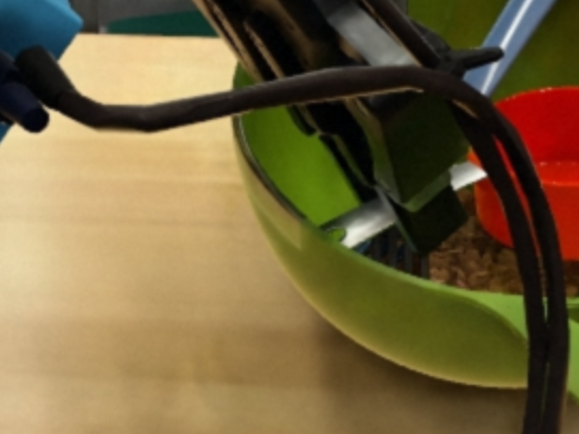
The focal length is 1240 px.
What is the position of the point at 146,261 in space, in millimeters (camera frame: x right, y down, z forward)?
(-56, 18, 494)

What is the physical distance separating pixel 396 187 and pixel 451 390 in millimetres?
117

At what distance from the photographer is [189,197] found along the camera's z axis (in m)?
0.520

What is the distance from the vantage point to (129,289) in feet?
1.588

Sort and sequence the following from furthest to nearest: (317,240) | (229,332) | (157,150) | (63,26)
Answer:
1. (157,150)
2. (229,332)
3. (317,240)
4. (63,26)

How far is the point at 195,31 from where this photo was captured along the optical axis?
182.9 centimetres

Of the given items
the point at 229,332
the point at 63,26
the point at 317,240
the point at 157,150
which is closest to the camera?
the point at 63,26

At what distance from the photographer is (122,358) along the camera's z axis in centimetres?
46.0

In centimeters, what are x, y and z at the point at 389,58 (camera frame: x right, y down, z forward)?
(2.6, -4.1, 32.2)

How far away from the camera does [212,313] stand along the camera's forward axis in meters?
0.473

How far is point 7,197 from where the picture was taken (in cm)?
52.4

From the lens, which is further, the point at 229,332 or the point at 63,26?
the point at 229,332

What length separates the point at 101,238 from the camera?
50.5 centimetres

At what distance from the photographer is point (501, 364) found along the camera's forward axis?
37.5 cm

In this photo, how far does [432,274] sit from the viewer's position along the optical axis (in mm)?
459

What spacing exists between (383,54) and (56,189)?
0.240 meters

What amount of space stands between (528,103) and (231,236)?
5.10 inches

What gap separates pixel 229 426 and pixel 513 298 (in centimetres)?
12.9

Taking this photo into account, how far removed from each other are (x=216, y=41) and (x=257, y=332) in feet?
0.602

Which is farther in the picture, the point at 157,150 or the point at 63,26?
the point at 157,150

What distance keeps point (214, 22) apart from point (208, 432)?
0.141 m

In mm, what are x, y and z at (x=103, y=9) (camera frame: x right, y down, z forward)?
(-276, -309, 1884)

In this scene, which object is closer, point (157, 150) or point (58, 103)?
point (58, 103)
